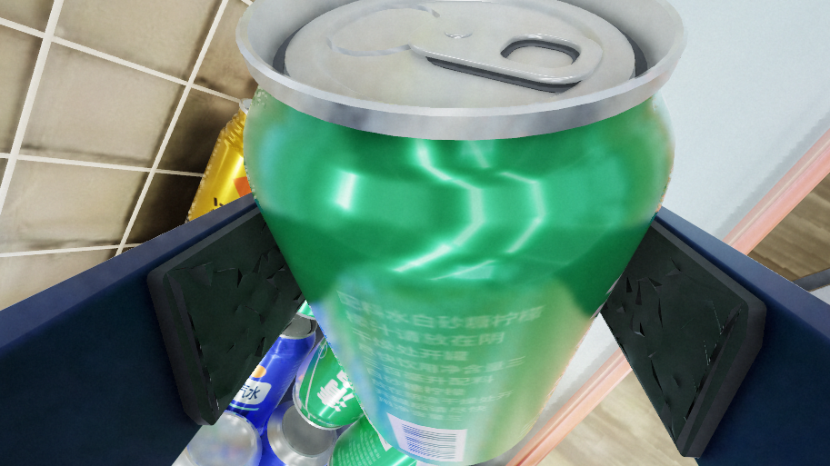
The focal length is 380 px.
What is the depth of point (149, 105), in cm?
22.7
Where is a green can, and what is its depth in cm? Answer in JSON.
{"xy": [385, 140], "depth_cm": 3.6}
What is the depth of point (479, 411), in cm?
7.2
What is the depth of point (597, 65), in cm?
4.7
